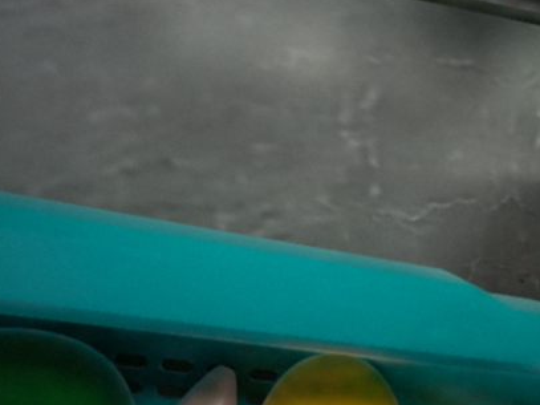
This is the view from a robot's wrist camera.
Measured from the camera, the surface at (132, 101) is 17.5 cm away.
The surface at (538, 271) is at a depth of 19.3 cm.
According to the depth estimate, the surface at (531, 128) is 19.2 cm from the camera.
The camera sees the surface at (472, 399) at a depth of 13.0 cm.
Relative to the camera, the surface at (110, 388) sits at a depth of 13.4 cm.
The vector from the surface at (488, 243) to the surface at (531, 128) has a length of 5.3 cm.
